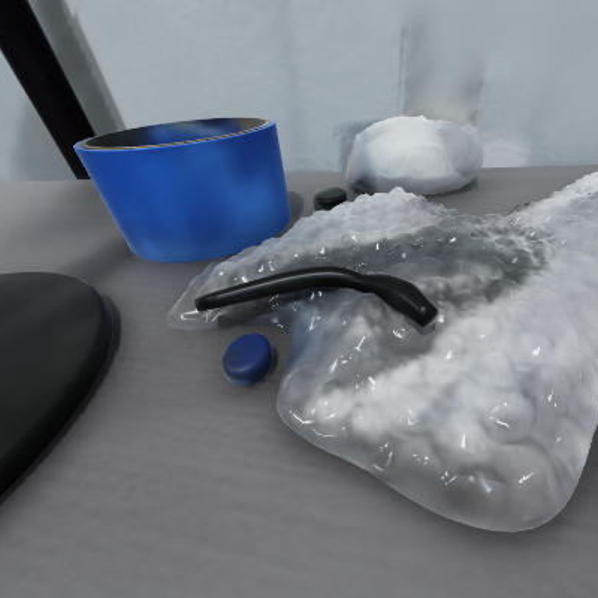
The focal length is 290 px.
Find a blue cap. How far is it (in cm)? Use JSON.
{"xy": [245, 361], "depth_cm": 6.9}
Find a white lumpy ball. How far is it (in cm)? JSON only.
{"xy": [395, 162], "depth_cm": 15.5}
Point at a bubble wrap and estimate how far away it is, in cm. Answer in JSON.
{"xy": [361, 375], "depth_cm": 6.0}
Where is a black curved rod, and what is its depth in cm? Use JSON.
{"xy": [402, 304], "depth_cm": 6.9}
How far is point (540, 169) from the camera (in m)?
0.19
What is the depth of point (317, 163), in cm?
35.3
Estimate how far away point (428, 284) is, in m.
0.08
